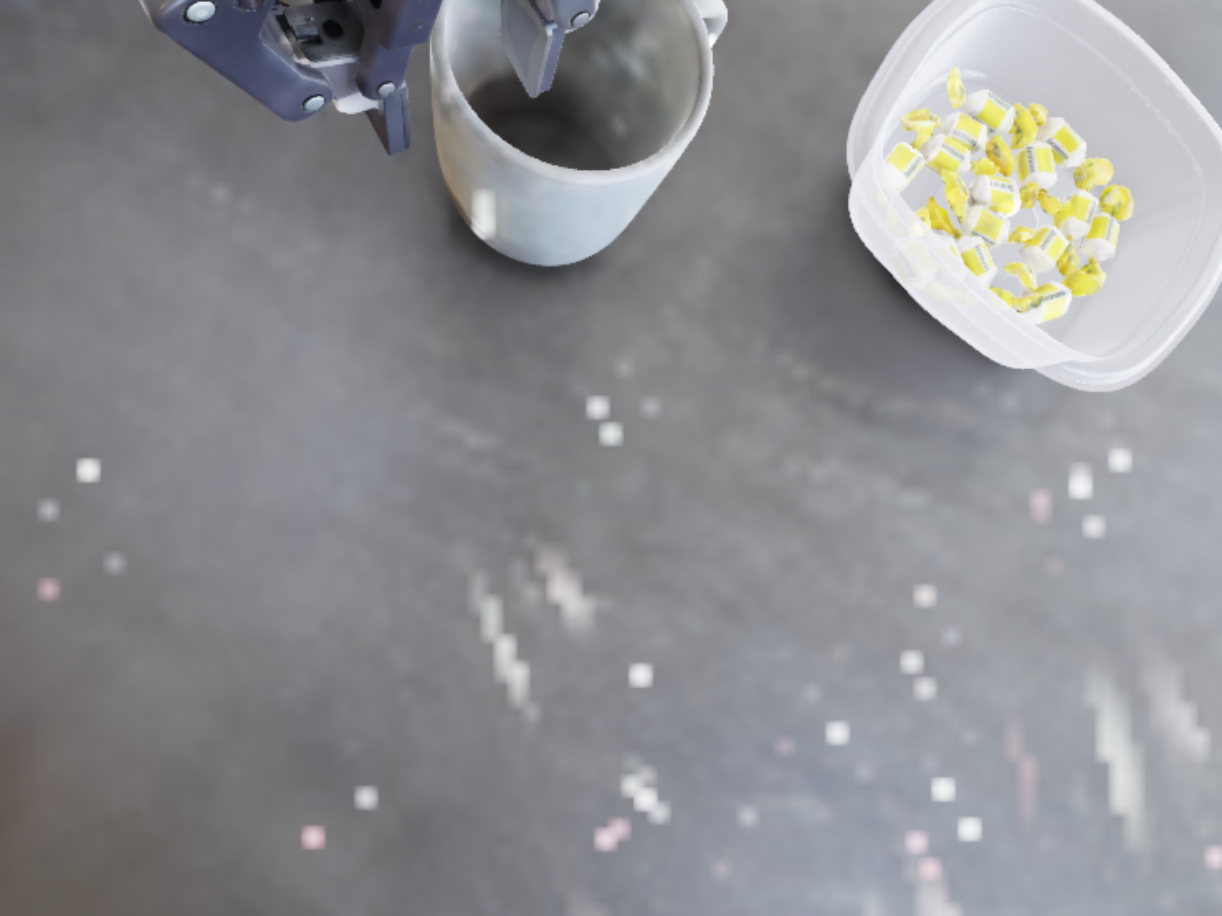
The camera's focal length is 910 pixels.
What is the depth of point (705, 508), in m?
0.384
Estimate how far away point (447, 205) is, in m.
0.375
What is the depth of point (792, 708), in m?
0.380
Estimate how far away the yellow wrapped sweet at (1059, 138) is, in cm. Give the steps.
Actual size: about 4.4 cm
Endpoints: (1032, 104), (1087, 173)
Size in pixels = sqrt((1087 - 1032)^2 + (173 - 104)^2) = 88 px
Distance = focal length * actual size / size in pixels = 910 * 4.4 / 88 = 45.5 cm
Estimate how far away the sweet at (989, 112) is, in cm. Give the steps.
Actual size: about 4.9 cm
Endpoints: (947, 88), (1033, 138)
Size in pixels = sqrt((1033 - 947)^2 + (138 - 88)^2) = 99 px
Distance = focal length * actual size / size in pixels = 910 * 4.9 / 99 = 45.0 cm
